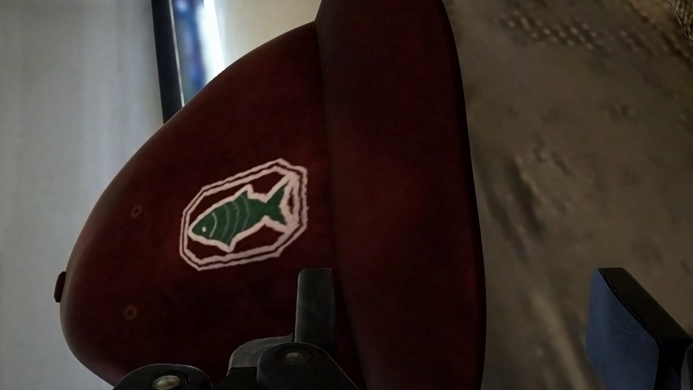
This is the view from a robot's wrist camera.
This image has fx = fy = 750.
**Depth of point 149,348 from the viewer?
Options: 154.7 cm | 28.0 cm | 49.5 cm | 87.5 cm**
28.0 cm

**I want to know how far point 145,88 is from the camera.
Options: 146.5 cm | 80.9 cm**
80.9 cm

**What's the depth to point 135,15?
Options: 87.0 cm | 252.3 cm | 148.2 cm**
87.0 cm

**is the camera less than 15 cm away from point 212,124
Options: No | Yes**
No

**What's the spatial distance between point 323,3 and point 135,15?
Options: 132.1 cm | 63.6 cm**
63.6 cm

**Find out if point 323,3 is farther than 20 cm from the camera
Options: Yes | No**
Yes

